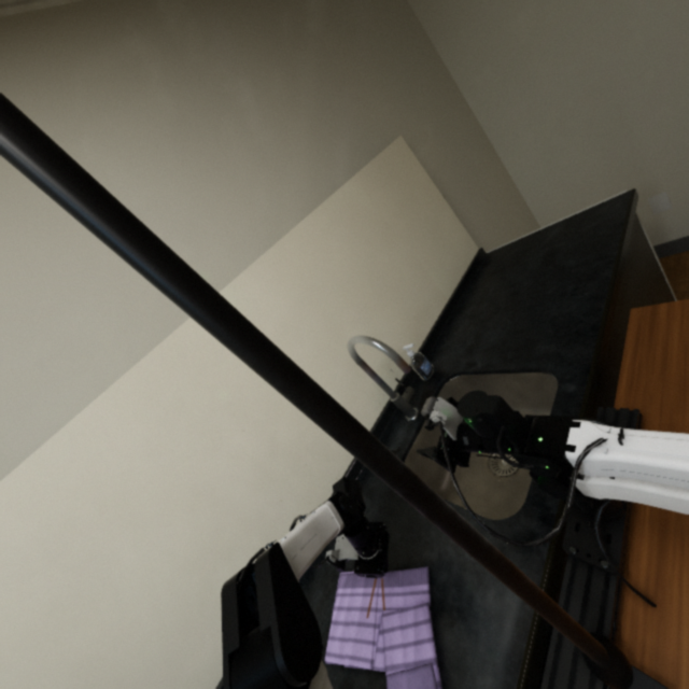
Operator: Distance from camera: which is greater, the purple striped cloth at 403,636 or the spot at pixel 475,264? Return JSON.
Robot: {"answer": "spot at pixel 475,264"}
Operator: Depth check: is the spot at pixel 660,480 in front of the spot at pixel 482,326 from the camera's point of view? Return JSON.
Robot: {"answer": true}
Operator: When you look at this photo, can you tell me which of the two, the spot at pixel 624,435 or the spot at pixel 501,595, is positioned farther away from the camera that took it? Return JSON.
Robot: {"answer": "spot at pixel 501,595"}
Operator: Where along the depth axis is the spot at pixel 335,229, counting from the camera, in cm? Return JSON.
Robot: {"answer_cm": 110.4}
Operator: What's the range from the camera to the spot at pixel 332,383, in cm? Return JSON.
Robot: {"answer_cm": 101.1}
